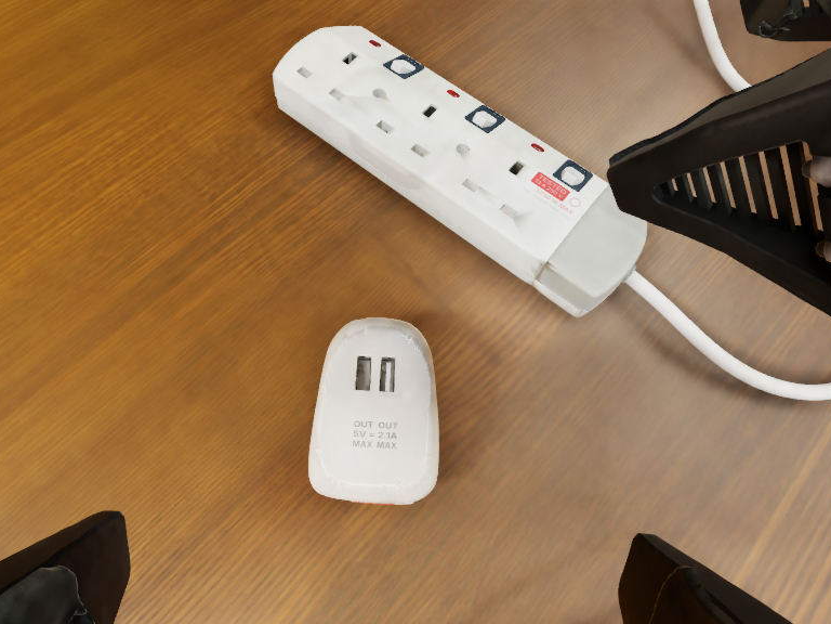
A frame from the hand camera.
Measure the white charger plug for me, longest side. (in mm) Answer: 69 millimeters
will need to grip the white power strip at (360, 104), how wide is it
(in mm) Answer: 66 millimeters
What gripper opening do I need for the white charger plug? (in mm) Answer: 45 millimeters
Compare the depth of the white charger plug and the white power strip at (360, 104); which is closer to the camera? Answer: the white charger plug
